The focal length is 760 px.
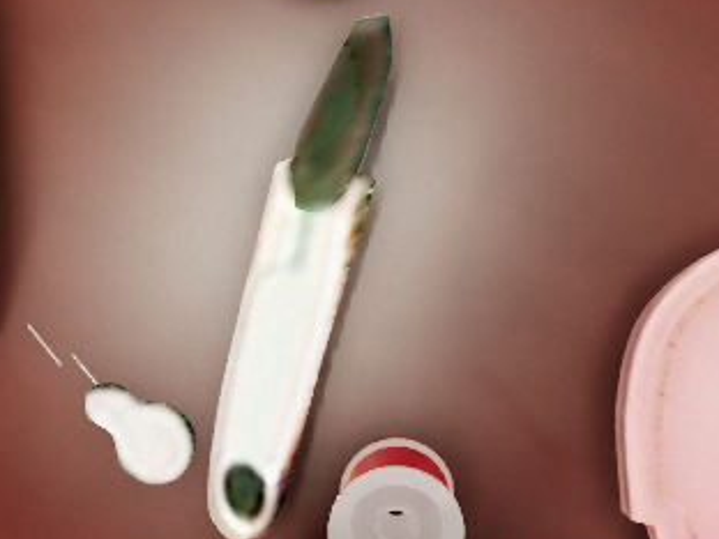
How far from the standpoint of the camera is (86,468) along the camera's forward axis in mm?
150

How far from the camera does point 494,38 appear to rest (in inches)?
5.88

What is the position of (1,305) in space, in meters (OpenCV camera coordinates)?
(-0.077, 0.005, 0.152)

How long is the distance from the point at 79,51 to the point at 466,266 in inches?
3.71

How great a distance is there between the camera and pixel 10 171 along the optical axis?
15.4 centimetres

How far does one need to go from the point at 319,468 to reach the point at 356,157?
0.061m

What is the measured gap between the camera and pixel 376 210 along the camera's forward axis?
14.9 centimetres

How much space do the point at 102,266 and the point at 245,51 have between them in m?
0.053

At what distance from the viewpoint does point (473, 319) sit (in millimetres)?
147

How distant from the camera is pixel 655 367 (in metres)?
0.136

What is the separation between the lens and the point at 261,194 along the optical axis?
15.0 cm

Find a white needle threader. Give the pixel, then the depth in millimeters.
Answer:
(160, 429), 147 millimeters

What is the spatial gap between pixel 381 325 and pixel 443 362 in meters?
0.014

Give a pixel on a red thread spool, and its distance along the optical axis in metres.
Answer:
[395,471], 0.118 metres

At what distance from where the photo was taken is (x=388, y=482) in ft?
0.387

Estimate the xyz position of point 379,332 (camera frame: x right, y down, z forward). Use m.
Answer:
(0.004, 0.012, 0.148)
